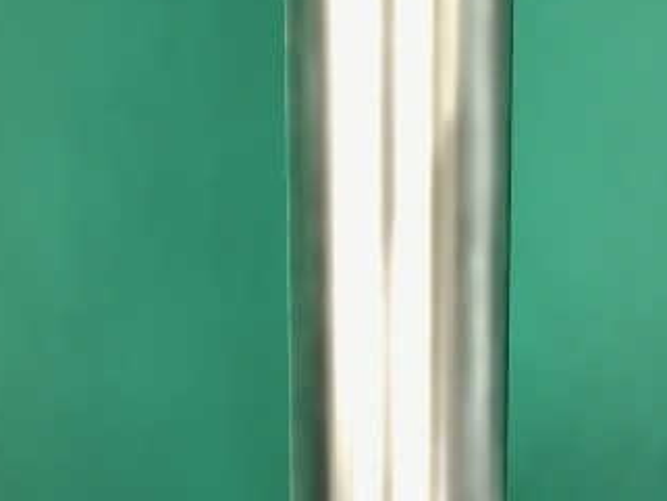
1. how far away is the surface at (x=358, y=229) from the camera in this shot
10.5 cm
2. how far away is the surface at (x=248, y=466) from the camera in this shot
19.5 cm
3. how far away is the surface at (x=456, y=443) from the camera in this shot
10.7 cm
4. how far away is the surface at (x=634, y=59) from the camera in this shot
18.4 cm
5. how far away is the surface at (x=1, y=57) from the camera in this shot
19.2 cm
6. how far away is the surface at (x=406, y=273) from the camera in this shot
10.5 cm
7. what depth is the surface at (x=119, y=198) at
19.2 cm
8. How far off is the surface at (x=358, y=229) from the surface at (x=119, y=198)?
9.1 cm
